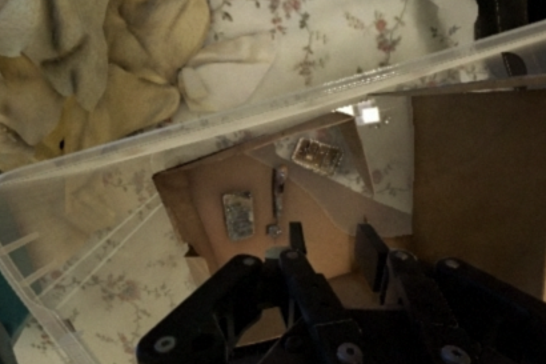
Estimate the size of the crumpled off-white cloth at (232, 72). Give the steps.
Actual span ≈ 13.7 cm
Edges: (180, 90), (274, 58)
Span in pixels = √((274 − 180)² + (90 − 58)²) = 99 px
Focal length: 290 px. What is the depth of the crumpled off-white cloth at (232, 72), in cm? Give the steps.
Distance = focal length × actual span / span in pixels = 290 × 13.7 / 99 = 40.1 cm
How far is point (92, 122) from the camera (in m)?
0.337
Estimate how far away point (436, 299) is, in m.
0.091
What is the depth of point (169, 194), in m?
0.387
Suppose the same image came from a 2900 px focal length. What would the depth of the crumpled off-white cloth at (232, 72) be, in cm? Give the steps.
Distance = focal length × actual span / span in pixels = 2900 × 13.7 / 99 = 401.3 cm
